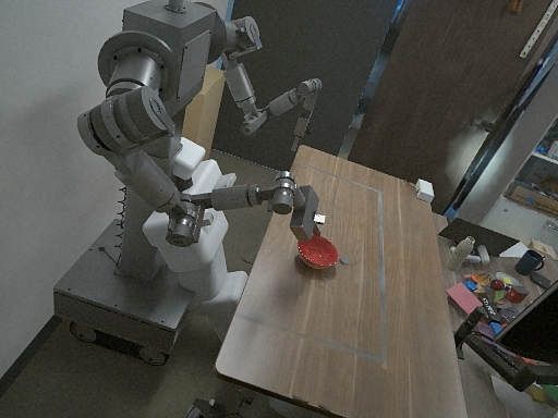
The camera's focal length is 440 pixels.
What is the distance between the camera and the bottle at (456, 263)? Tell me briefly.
About 2.02 meters.

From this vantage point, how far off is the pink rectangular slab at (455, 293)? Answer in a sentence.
I'd say 1.85 meters.

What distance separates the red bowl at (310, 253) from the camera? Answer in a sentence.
The depth is 1.66 meters.

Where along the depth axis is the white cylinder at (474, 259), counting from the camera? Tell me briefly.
2.08 meters.

